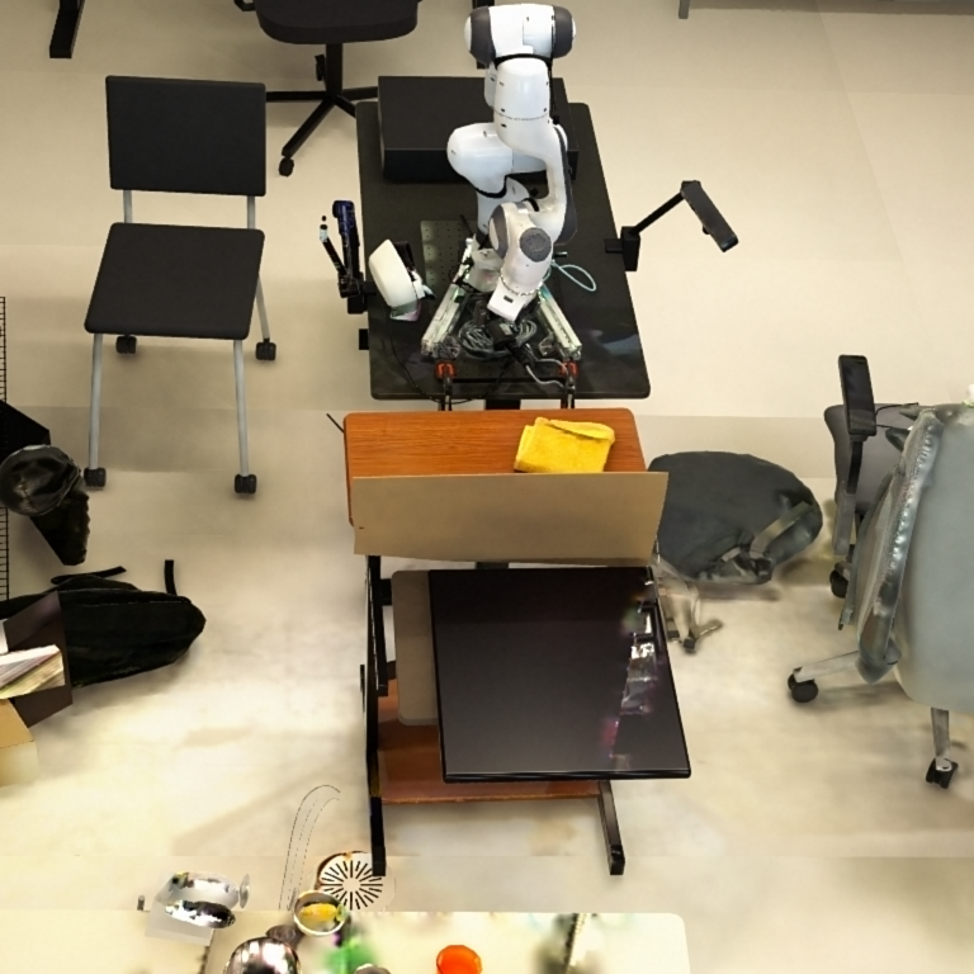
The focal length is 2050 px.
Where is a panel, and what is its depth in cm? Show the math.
Position in the image: (409, 506)
Endpoints: (352, 519), (660, 519)
Size in pixels = 660 − 352 = 308 px
Physical size ≈ 59.6 cm
Distance = focal length × physical size / size in pixels = 2050 × 59.6 / 308 = 396.7 cm
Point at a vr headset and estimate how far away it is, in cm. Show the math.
Position in the image: (400, 260)
Endpoints: (381, 245), (418, 316)
Size in pixels = √((418 − 381)² + (316 − 245)²) = 80 px
Physical size ≈ 17.8 cm
Distance = focal length × physical size / size in pixels = 2050 × 17.8 / 80 = 456.1 cm
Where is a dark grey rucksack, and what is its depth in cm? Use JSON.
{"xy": [729, 526], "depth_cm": 493.4}
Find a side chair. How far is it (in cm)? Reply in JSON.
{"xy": [142, 292], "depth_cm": 498.8}
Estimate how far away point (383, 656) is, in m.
3.883
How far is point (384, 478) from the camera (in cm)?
381.8
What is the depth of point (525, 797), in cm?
435.6
